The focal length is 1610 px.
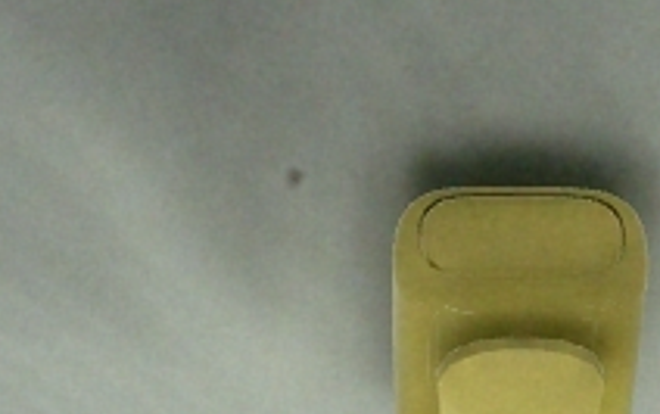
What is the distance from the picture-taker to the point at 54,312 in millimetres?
170

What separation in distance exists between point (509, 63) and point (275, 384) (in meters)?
0.056

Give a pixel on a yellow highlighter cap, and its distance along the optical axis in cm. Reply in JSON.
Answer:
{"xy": [496, 362], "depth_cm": 14.1}

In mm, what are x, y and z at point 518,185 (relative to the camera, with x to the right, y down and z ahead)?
(18, -2, 150)

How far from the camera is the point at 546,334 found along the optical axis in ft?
0.469

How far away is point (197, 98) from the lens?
0.144 meters

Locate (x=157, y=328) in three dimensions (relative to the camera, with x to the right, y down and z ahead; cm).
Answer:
(-1.8, 1.3, 17.1)

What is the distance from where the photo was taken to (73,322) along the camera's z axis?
17.1 centimetres

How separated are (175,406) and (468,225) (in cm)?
5.3

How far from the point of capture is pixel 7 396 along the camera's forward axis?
183 mm

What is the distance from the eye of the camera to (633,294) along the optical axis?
14.1cm

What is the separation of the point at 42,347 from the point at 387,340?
0.121 feet

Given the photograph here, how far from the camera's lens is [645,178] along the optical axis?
0.487 feet

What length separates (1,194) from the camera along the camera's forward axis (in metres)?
0.155
